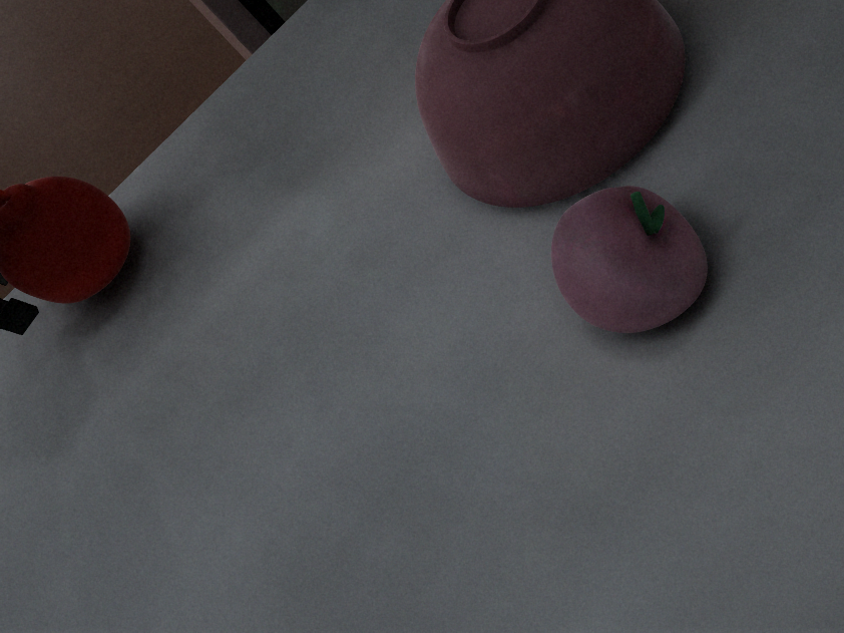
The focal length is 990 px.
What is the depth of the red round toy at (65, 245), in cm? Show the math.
Actual span ~ 8.1 cm
Edge pixels: (65, 176), (65, 303)
Apparent span = 303 - 176 = 127 px
Depth = focal length * actual span / apparent span = 990 * 8.1 / 127 = 63.1 cm
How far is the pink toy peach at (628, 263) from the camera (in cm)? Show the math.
Actual span ~ 6.4 cm
Edge pixels: (593, 192), (660, 326)
Apparent span = sqrt((660 - 593)**2 + (326 - 192)**2) = 150 px
Depth = focal length * actual span / apparent span = 990 * 6.4 / 150 = 42.2 cm
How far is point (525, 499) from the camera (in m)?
0.422
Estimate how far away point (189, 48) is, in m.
2.352
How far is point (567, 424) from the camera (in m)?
0.432
